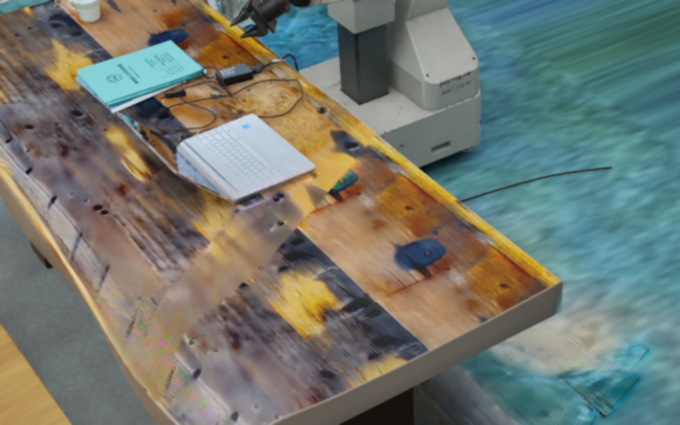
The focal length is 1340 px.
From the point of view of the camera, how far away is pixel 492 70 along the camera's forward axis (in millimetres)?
4992

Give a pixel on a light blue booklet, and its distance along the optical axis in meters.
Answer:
[80,81], 3.712 meters

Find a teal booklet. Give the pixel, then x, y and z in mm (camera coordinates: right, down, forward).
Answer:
(175, 61), at (-460, -422, 3753)

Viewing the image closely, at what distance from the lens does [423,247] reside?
3.051 meters

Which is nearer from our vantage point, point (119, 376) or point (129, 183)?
point (129, 183)

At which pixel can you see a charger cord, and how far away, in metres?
(181,93), 3.636 metres

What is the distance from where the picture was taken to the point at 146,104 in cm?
363.1

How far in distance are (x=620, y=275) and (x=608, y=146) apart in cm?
69.3

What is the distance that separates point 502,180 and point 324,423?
1.887 metres

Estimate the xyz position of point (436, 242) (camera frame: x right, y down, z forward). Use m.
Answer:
(0.221, 0.068, 3.062)

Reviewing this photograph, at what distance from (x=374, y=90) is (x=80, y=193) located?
4.510ft

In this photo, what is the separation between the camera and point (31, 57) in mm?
3860

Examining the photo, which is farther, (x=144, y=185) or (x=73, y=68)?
(x=73, y=68)

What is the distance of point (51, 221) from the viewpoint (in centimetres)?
322.4

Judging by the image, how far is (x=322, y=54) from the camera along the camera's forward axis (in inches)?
203.06

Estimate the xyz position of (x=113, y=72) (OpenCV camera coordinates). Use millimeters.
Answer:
(-628, -390, 3723)

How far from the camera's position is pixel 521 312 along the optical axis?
2.889 metres

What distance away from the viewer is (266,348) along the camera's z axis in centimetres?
279.9

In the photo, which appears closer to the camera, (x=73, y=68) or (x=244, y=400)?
(x=244, y=400)

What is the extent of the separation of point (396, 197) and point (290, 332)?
52.7 centimetres

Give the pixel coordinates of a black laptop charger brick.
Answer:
(227, 73)
